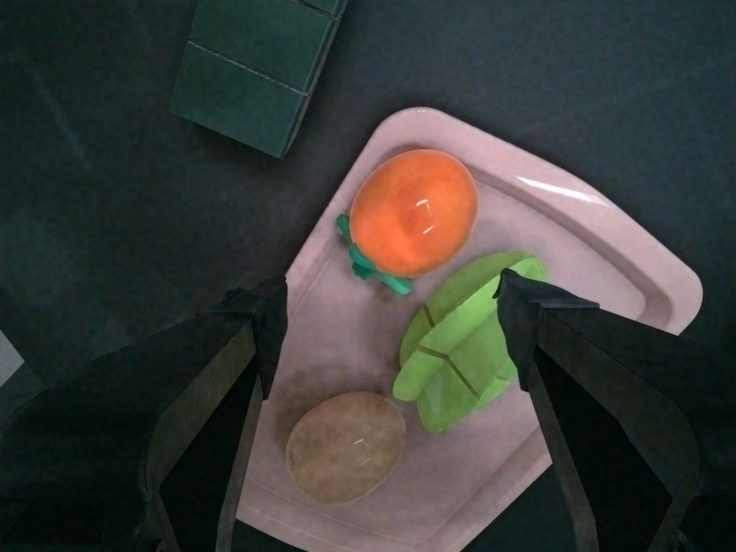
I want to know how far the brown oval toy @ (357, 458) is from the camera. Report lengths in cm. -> 22.4 centimetres, roughly.
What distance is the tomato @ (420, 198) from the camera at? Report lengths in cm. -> 17.9 centimetres, roughly.
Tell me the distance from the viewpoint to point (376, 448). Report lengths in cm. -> Its depth is about 22.5 centimetres.
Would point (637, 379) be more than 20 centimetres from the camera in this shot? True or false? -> false
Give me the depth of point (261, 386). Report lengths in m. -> Roughly 0.129 metres from the viewpoint.
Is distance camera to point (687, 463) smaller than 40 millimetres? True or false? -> false
